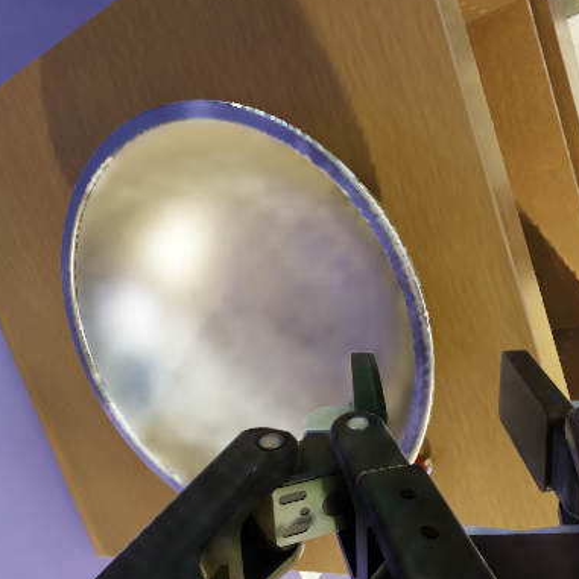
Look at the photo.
So how far away from us is the drawer at column 561, row 84 in this picture?
approximately 0.563 meters

So how far away from us is point column 125, row 403 in this picture?
approximately 0.320 meters

So how far away from us is point column 178, row 477 in this picture?
approximately 0.305 meters

So how far away from us is point column 88, row 49 in this picture?
approximately 0.355 meters

So how far away from us is point column 122, row 360 in this picture?
approximately 0.327 meters

So how far away from us is point column 456, row 29 in this picture?
approximately 0.256 meters

Depth to point column 233, row 189, please.
approximately 0.309 meters

How far is point column 388, row 525 from me, looking through this camera?
approximately 0.085 meters

